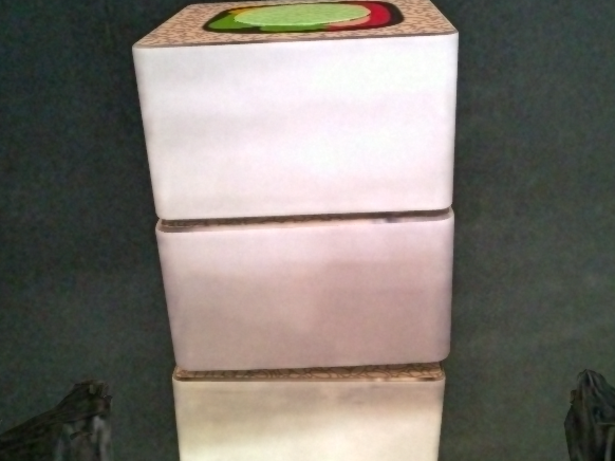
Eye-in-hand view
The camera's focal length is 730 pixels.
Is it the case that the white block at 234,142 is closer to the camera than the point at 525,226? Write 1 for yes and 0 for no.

1

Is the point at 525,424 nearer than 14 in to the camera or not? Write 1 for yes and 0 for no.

1

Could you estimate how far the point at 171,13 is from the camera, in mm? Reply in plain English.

The distance between the lens and the point at 171,13 is 116 mm.

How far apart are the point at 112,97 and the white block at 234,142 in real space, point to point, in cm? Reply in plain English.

A string stretched from the point at 112,97 to the white block at 234,142 would measure 4.5 cm.

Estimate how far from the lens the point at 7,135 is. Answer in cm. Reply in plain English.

Seen from the camera, the point at 7,135 lies at a depth of 12.5 cm.

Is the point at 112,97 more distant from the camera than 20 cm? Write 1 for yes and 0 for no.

0

